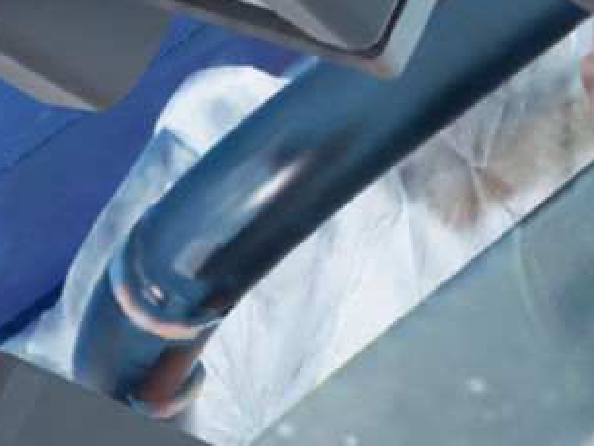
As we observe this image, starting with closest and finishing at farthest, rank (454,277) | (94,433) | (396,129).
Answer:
1. (94,433)
2. (396,129)
3. (454,277)

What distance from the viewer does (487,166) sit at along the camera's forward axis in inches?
42.81

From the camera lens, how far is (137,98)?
117.5 centimetres

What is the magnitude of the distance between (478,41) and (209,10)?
1.081 ft

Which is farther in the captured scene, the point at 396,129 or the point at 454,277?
the point at 454,277

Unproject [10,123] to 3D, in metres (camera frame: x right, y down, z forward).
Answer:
(-0.123, -0.043, 1.107)

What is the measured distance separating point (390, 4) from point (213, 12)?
1.6 centimetres

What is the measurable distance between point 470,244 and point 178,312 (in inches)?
22.67

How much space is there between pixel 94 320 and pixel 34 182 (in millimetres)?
638

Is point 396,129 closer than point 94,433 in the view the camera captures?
No

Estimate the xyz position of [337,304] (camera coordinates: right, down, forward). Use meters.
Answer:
(0.016, 0.031, 0.980)

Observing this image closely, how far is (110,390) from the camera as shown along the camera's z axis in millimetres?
549

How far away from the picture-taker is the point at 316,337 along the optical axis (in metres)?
0.984

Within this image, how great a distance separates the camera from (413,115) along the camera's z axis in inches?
20.09

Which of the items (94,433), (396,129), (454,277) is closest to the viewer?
(94,433)

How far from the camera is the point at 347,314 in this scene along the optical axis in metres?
0.974

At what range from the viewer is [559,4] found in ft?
1.700

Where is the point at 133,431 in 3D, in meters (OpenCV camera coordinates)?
(-0.016, 0.020, 0.249)

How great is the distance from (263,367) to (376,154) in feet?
1.594

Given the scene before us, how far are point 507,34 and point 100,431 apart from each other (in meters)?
0.282

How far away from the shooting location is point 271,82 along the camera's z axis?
986 millimetres

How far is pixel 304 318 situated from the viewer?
39.03 inches
